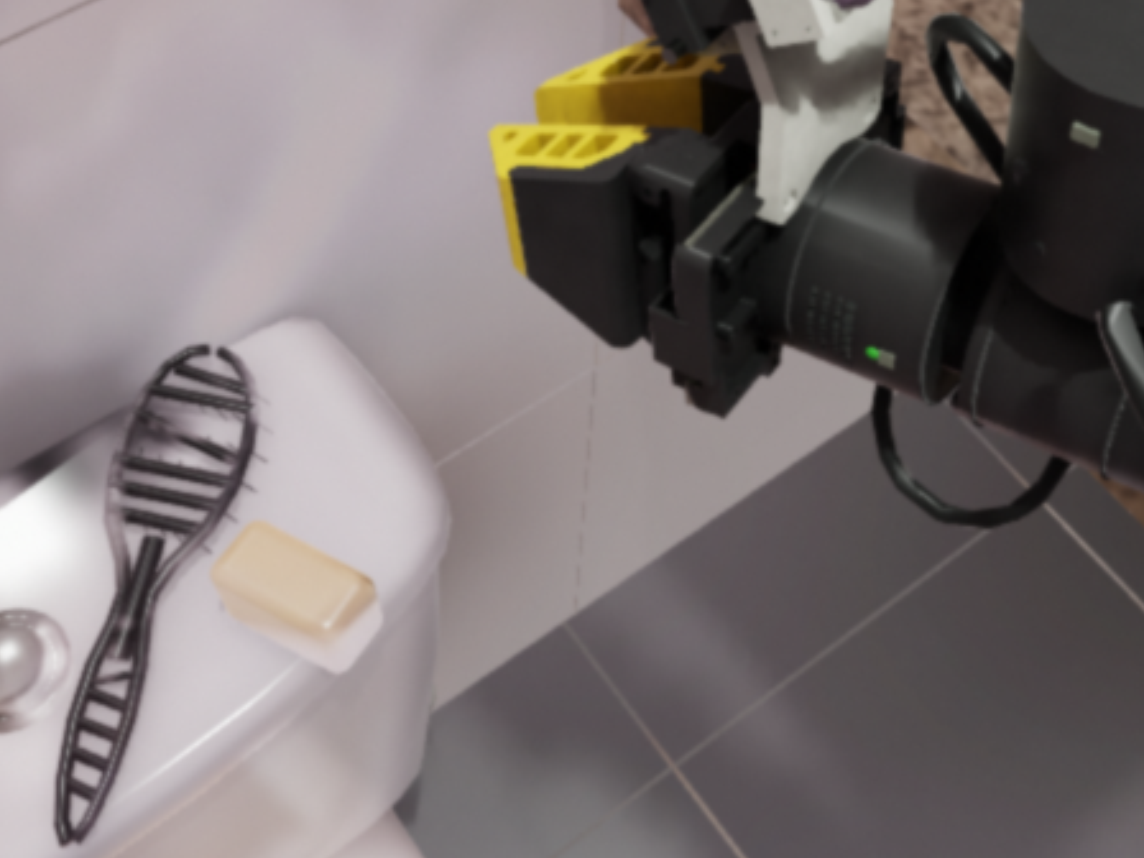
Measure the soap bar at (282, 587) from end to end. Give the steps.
Actual size ≈ 7.0 cm
Endpoints: (222, 556), (372, 635)
Apparent size = √((372 - 222)² + (635 - 556)²) = 170 px
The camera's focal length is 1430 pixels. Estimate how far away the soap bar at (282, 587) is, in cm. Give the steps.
Depth = focal length · actual size / apparent size = 1430 · 7.0 / 170 = 58.9 cm
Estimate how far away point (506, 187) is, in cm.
37.7
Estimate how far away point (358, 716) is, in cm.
70.9
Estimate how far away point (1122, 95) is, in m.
0.252
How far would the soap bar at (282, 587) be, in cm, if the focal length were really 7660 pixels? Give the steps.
Depth = focal length · actual size / apparent size = 7660 · 7.0 / 170 = 315.4 cm
